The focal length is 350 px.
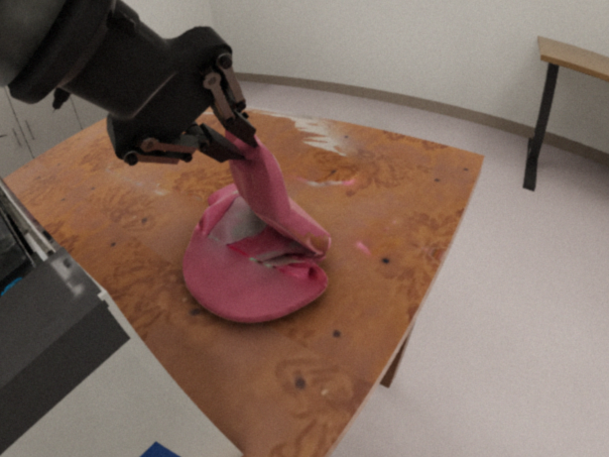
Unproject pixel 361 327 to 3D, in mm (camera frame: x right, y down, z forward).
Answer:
(50, 85, 288)

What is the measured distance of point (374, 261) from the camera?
1.132ft

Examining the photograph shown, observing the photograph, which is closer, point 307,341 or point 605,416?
point 307,341

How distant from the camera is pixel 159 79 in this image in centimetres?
14.6

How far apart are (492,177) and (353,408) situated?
1.836m

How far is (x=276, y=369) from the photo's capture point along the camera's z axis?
0.862 feet

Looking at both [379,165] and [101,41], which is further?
[379,165]

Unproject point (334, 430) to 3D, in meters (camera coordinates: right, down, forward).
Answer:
(0.024, 0.146, 0.221)

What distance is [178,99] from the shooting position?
17.6cm

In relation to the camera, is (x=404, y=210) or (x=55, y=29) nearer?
(x=55, y=29)

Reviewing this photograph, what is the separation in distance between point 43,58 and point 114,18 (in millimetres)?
37

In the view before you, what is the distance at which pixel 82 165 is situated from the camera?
571 millimetres

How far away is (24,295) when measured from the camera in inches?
3.07

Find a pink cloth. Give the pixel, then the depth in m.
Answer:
(250, 242), 0.333 m

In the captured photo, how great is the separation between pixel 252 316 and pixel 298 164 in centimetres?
27.3

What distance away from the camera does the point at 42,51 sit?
92 mm

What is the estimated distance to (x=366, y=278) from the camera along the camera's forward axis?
12.97 inches

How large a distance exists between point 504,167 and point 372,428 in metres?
1.636
